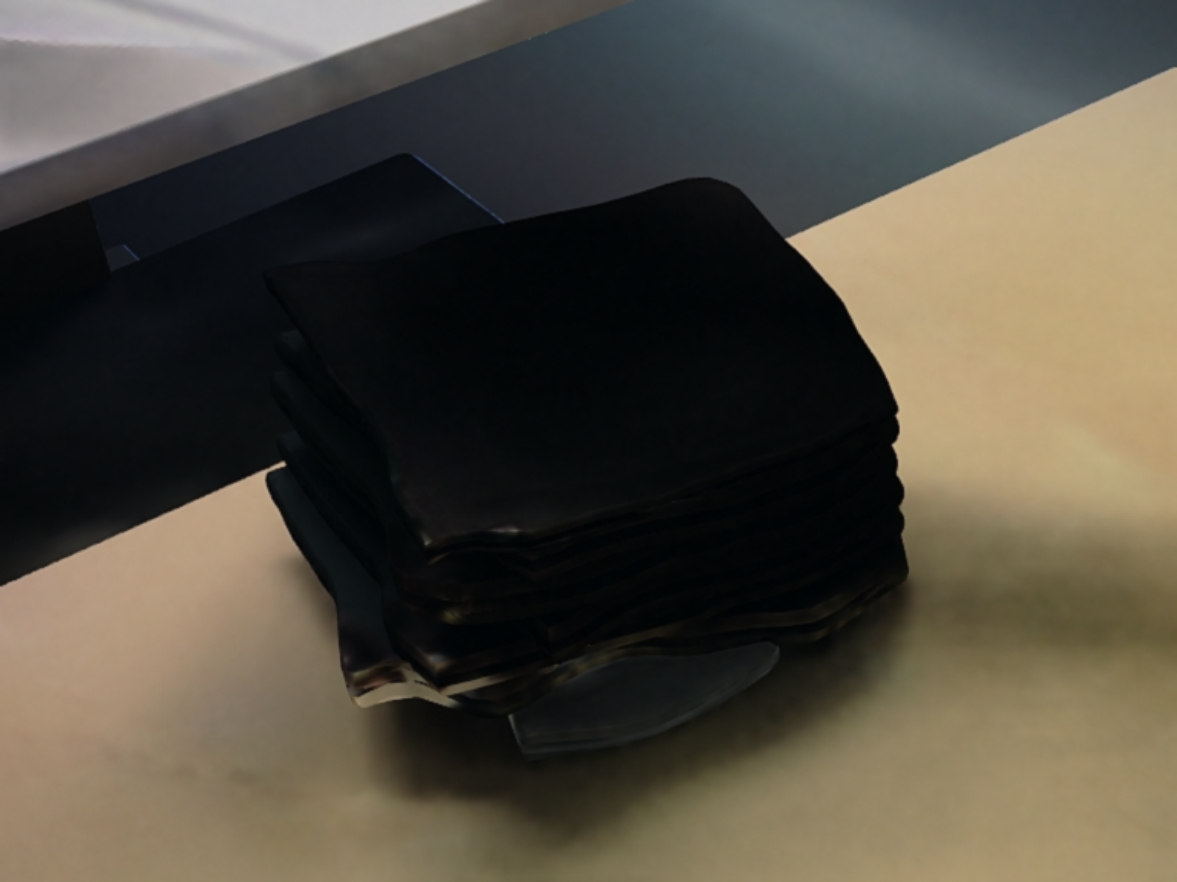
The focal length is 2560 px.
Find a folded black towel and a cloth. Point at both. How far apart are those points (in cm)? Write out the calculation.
Folded black towel: pixel (842, 467), depth ≈ 83.6 cm
Cloth: pixel (621, 702), depth ≈ 85.9 cm
Gap across the image ≈ 10.6 cm
Depth gap = 85.9 - 83.6 = 2.3 cm
Distance = √(gap across the image² + depth gap²) = √(10.6² + 2.3²) = 10.8 cm
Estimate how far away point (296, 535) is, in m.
0.928
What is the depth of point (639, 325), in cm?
87.3
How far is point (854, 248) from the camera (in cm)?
109.3
